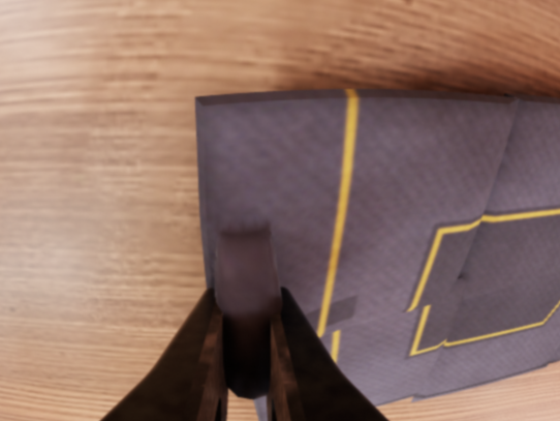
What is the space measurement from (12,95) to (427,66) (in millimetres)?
112

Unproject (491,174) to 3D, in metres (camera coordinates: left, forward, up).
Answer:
(-0.058, 0.104, 0.011)

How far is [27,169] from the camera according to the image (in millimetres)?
105

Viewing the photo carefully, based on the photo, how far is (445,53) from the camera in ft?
0.344

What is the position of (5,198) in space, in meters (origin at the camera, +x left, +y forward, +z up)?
(0.083, 0.108, 0.006)

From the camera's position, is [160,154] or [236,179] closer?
[236,179]

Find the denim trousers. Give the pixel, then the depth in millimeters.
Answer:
(473,247), 123 millimeters

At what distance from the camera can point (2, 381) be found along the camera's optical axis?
0.487 feet

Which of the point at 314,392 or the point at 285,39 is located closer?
the point at 314,392

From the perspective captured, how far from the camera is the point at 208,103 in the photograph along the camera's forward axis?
7.2 cm

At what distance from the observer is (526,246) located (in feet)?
0.416

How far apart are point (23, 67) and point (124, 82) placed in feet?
0.094

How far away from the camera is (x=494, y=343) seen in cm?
15.8

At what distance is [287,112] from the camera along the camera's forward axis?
76 millimetres

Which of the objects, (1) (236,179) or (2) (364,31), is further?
(2) (364,31)

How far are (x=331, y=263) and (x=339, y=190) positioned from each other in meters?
0.020

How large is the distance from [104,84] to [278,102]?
0.168ft

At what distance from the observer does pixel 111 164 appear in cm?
10.9
